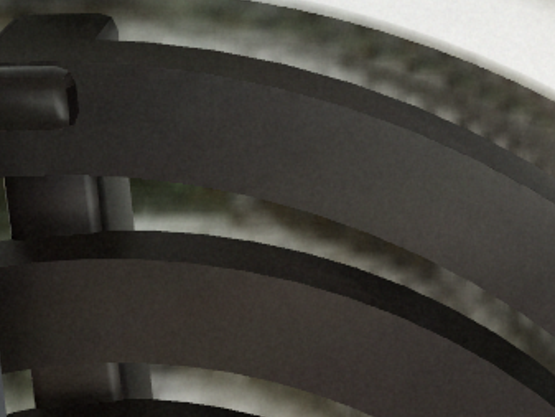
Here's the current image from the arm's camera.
pixel column 409, row 272 further than 0.2 meters from cam
Reply YES or NO. NO
So how far away from us is pixel column 233, row 208 in this picture in m? 0.110 meters
How far is pixel column 290, row 379 from me, looking through this camera in m? 0.101 meters
How much distance lies between pixel column 531, row 79 and pixel column 155, row 228, point to point in m? 0.029 meters
What's the as-the-crow-flies distance from pixel column 233, row 208 to pixel column 409, row 272 in m? 0.012 meters
Depth of pixel column 142, row 198 from the viewer in m? 0.111 meters
Tell me the distance from the camera to pixel column 155, row 228. Report lengths in m. 0.111 meters
